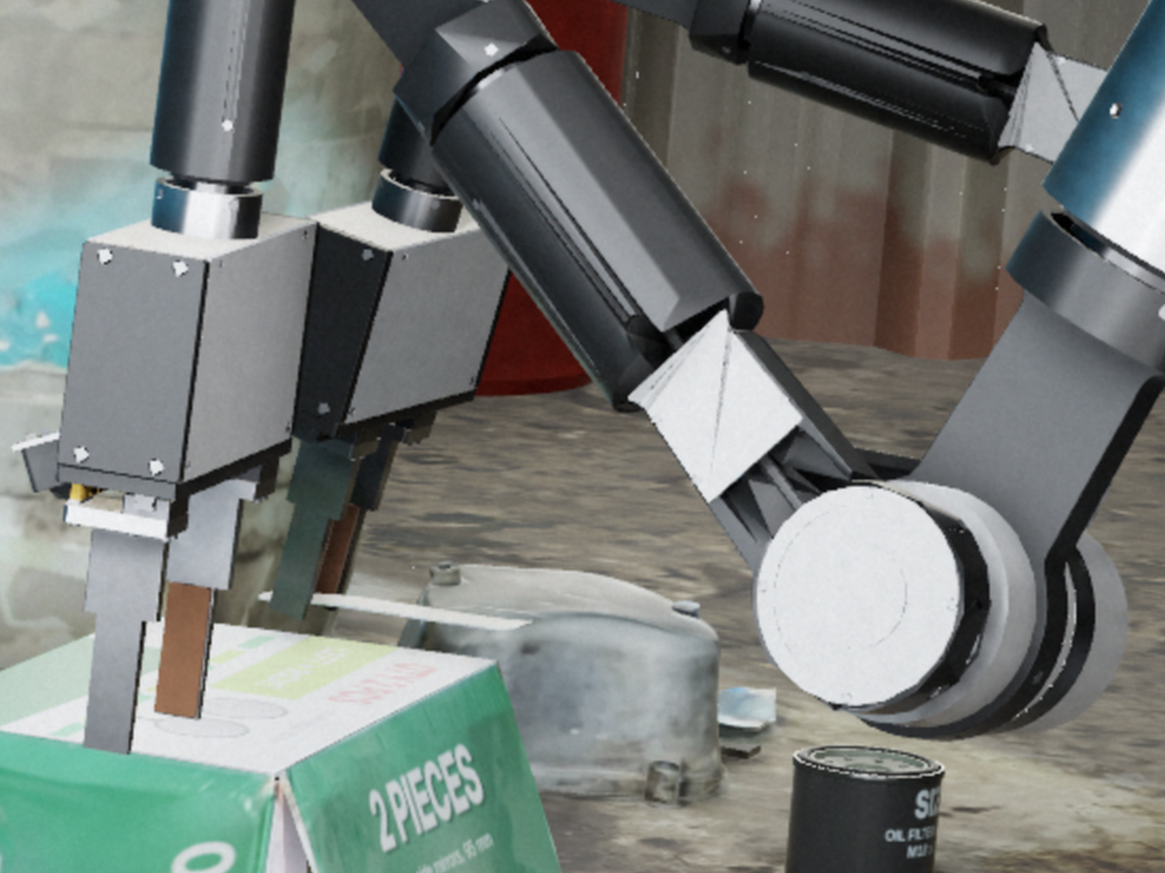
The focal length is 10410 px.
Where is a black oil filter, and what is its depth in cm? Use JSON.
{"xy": [882, 831], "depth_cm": 458.9}
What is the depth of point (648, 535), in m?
5.59
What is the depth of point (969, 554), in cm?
344.9
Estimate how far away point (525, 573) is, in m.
4.93
